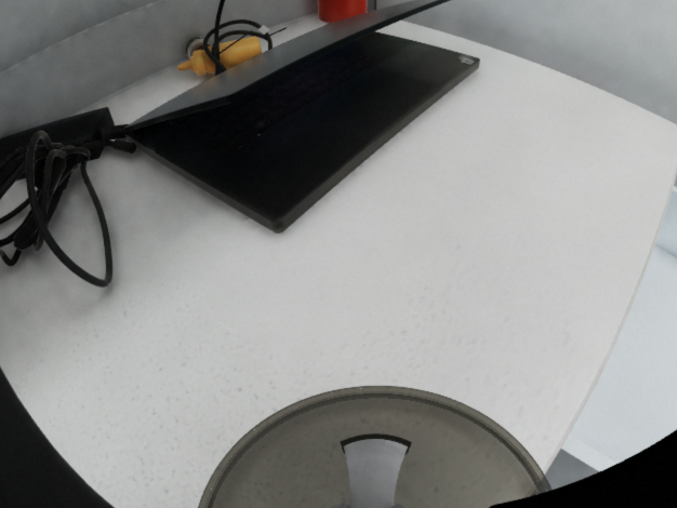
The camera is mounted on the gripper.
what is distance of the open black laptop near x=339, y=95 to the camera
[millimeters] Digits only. 406
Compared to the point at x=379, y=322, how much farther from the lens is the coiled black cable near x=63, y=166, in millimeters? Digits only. 55
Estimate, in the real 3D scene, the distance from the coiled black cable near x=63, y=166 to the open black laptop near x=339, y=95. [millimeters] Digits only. 274
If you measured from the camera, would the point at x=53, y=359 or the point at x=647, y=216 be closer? point at x=53, y=359
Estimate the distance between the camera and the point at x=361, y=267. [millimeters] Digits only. 278
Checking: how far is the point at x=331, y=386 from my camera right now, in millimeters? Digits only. 224
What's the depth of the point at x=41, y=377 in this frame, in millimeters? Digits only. 229
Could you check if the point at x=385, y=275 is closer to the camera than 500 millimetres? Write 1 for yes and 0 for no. 1
